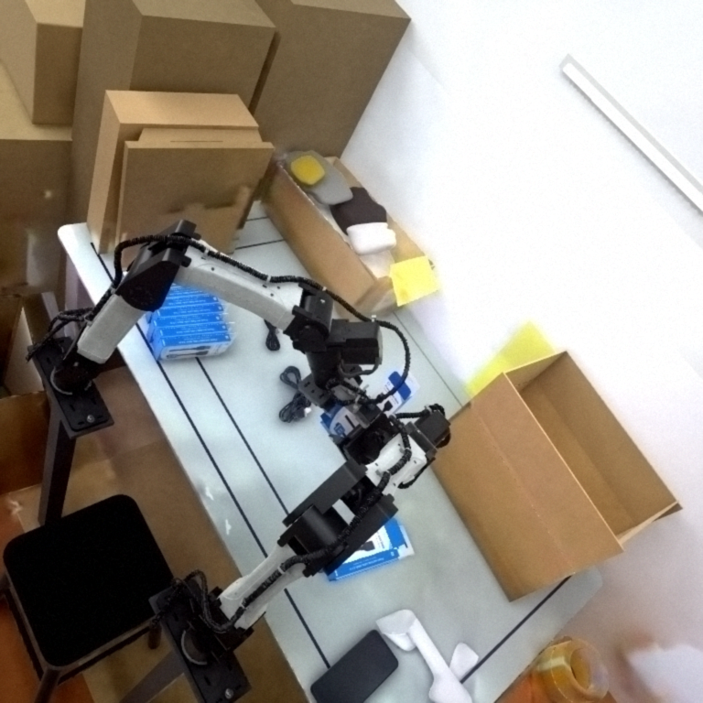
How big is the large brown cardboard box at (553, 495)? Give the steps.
True size: about 39.3 cm
Edges: (478, 392), (602, 561)
Size in the image = sqrt((602 - 478)^2 + (561 - 392)^2) = 210 px
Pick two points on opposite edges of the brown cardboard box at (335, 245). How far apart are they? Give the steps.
True size: about 26.3 cm
Edges: (306, 271), (381, 205)
Size in the image = sqrt((381 - 306)^2 + (271 - 205)^2) = 100 px
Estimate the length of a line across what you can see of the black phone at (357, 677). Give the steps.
True size: about 8.2 cm
Edges: (339, 658), (372, 693)
Size in the image = sqrt((372 - 339)^2 + (693 - 658)^2) = 48 px
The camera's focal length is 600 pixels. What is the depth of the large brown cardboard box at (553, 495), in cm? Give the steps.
Distance from the camera = focal length * true size / size in the image = 600 * 39.3 / 210 = 112.3 cm
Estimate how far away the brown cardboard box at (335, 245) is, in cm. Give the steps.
Distance from the camera = focal length * true size / size in the image = 600 * 26.3 / 100 = 157.8 cm
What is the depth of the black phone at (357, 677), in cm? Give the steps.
Distance from the camera = focal length * true size / size in the image = 600 * 8.2 / 48 = 102.5 cm
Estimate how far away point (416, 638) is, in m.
1.152
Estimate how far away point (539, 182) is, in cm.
133.5
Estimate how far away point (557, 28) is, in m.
1.218
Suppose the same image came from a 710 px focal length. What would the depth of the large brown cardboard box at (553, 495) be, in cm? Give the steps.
Distance from the camera = focal length * true size / size in the image = 710 * 39.3 / 210 = 132.9 cm
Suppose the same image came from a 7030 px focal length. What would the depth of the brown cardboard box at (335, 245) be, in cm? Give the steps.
Distance from the camera = focal length * true size / size in the image = 7030 * 26.3 / 100 = 1848.9 cm
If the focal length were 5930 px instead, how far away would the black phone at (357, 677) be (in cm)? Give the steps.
Distance from the camera = focal length * true size / size in the image = 5930 * 8.2 / 48 = 1013.0 cm
